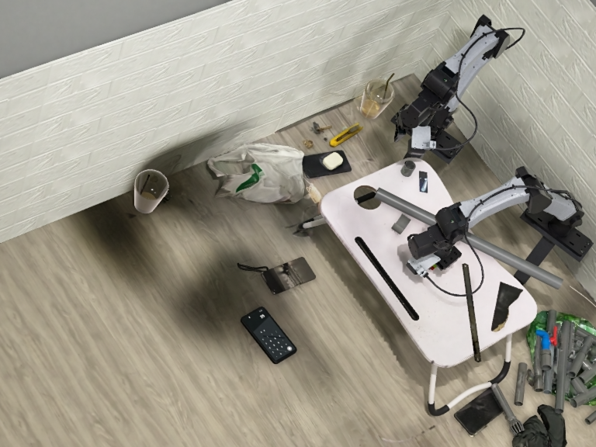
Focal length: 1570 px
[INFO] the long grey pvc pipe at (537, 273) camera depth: 4.3 metres
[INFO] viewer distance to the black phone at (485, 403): 4.4 metres
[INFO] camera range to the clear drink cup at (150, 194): 4.3 metres
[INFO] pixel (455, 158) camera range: 4.9 metres
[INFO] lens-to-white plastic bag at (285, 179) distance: 4.5 metres
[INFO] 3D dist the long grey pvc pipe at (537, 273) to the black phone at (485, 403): 0.4 metres
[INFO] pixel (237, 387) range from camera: 4.2 metres
